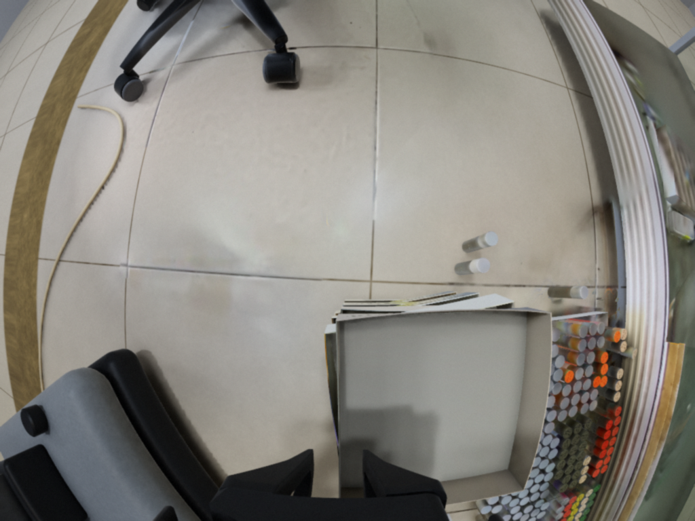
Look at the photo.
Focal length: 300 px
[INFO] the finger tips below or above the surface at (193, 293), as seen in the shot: Below.
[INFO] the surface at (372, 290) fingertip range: 275 millimeters.
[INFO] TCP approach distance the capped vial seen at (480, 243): 191 millimeters.
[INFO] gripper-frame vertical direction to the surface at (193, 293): Up.
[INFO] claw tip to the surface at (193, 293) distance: 355 millimeters.
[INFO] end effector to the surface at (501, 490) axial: 25 millimeters.
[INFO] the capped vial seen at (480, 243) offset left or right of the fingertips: Right 168 millimeters.
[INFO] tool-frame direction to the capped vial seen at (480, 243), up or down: Up.
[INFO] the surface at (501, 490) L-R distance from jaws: Right 125 millimeters.
